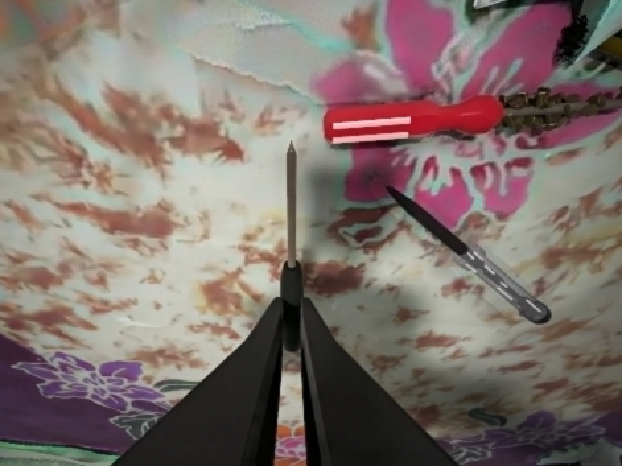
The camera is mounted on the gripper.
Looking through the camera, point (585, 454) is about 31.4 centimetres away.
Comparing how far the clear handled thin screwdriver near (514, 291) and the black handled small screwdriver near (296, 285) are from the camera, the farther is the clear handled thin screwdriver.
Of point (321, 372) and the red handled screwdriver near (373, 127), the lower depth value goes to point (321, 372).
